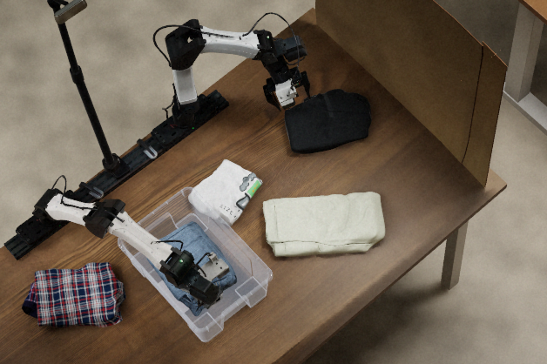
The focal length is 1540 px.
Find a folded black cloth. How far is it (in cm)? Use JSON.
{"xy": [328, 131], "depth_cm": 461.3}
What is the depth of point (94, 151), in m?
5.482
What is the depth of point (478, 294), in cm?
523.3
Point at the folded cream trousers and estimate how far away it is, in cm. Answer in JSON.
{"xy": [333, 232], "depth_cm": 447.9}
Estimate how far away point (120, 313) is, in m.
4.406
